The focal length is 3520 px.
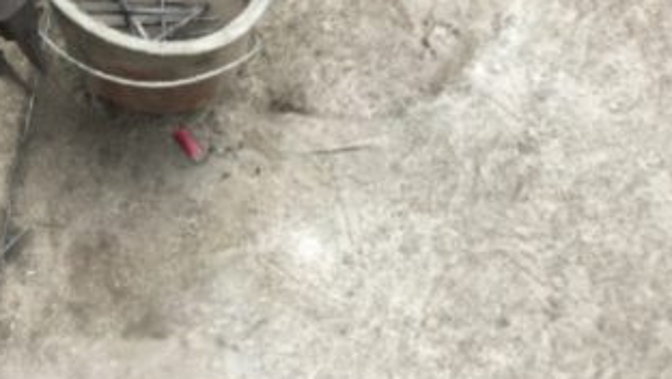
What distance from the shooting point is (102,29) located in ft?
12.564

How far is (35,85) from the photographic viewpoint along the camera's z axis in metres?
4.061

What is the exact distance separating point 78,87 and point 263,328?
1.200 ft

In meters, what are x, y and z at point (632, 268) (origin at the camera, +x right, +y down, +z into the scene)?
(0.339, 0.090, 4.040)

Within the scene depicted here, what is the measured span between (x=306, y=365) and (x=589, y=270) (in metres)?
0.349

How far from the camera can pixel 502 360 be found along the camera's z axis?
397.3cm

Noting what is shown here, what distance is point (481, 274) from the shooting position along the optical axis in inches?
158.21

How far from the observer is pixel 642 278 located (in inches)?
158.87

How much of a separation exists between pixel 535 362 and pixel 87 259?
52.0cm

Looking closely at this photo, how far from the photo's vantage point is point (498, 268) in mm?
4024

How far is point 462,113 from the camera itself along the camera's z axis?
4109mm

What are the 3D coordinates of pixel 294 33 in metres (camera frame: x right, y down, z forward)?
(-0.049, -0.184, 4.136)

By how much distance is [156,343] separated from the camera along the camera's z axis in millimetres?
3948

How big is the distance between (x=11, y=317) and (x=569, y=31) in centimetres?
75.7

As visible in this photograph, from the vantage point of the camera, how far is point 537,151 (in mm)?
4096

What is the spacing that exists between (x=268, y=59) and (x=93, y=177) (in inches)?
10.14

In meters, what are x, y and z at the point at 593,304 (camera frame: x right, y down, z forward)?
(0.293, 0.131, 4.015)
